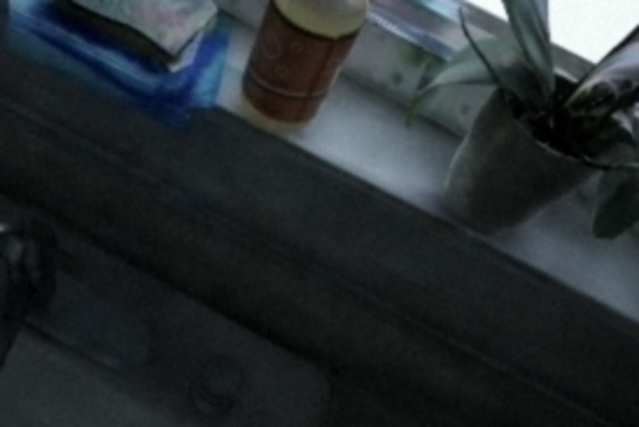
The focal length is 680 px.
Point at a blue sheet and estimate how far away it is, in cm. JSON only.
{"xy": [106, 59], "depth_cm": 52.0}
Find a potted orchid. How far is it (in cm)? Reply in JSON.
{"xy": [488, 185], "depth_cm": 46.7}
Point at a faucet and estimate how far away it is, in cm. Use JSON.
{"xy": [24, 253], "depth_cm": 56.6}
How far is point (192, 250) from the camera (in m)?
0.706
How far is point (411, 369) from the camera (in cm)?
69.1
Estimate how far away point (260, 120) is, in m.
0.514
